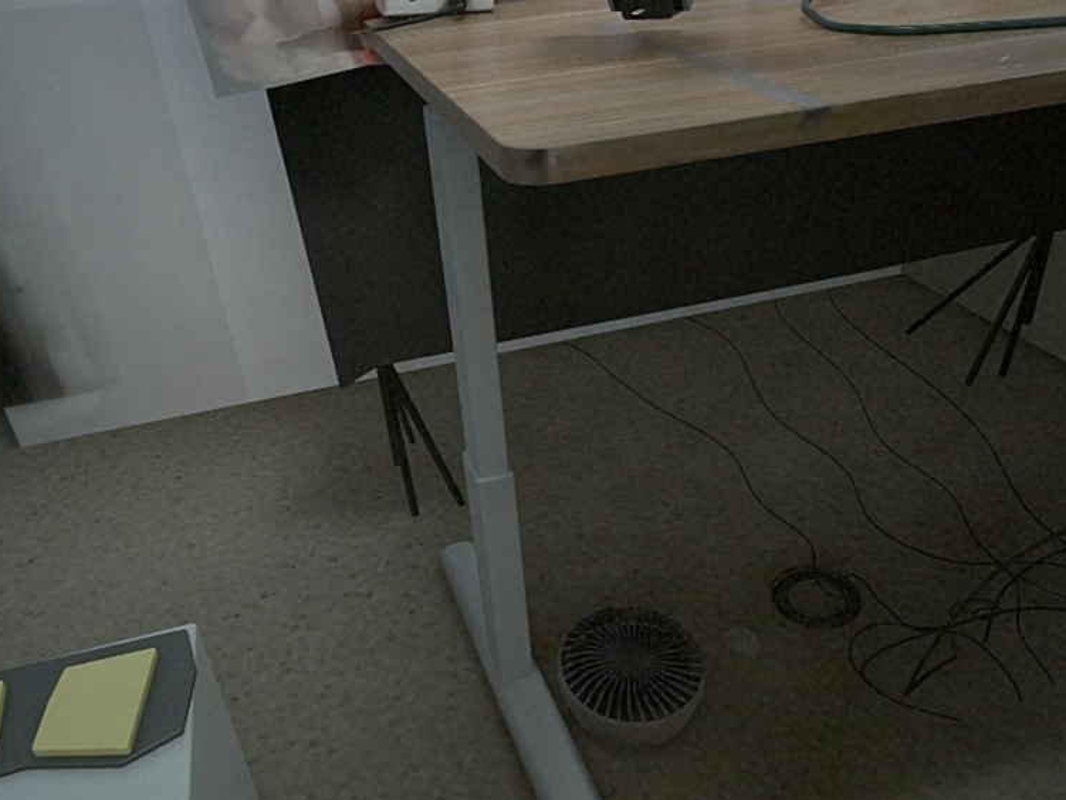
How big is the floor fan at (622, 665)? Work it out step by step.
Actual size ≈ 20.9 cm
Edge pixels: (578, 621), (683, 726)
Size in pixels = √((683 − 578)² + (726 − 621)²) = 148 px
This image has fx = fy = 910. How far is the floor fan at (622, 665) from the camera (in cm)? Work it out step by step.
Distance = focal length × actual size / size in pixels = 910 × 20.9 / 148 = 128.5 cm
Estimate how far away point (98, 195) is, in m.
1.854
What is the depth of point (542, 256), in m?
1.437
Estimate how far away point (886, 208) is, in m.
1.571
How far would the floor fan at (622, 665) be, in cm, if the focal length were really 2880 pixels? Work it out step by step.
Distance = focal length × actual size / size in pixels = 2880 × 20.9 / 148 = 406.7 cm
